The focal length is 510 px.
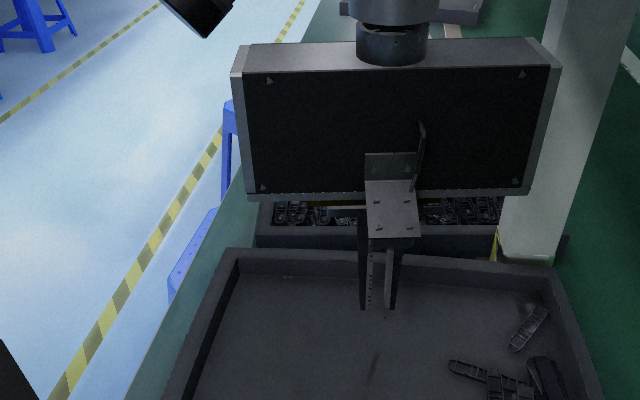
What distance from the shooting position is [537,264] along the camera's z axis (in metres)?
0.460

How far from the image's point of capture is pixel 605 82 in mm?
354

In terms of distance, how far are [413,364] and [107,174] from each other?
1.937m

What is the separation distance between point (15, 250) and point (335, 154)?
178.6 cm

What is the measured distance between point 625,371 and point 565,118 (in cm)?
21.1

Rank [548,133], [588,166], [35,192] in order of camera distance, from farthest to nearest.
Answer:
[35,192] > [588,166] > [548,133]

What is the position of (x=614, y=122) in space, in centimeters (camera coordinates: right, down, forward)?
(42.6, -11.2, 74.4)

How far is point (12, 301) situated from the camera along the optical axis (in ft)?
5.037

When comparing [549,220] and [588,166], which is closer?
[549,220]

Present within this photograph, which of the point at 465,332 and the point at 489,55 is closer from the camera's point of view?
the point at 489,55

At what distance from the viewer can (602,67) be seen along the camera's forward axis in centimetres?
34.9

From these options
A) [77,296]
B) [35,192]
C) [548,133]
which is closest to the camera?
[548,133]

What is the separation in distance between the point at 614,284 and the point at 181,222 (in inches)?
60.61

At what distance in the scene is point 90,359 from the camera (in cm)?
135.9

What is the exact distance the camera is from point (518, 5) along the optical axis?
1.215m

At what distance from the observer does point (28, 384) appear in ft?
3.057

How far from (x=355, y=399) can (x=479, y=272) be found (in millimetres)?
162

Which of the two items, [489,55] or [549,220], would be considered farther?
[549,220]

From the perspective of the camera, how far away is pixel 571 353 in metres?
0.393

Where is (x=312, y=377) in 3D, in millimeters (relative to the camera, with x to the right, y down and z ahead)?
(-6, 138, 401)

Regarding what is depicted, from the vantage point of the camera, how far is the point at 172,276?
3.133 feet

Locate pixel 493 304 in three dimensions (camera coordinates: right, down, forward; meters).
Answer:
(0.153, 0.092, 0.454)

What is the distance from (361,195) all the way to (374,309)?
193 millimetres
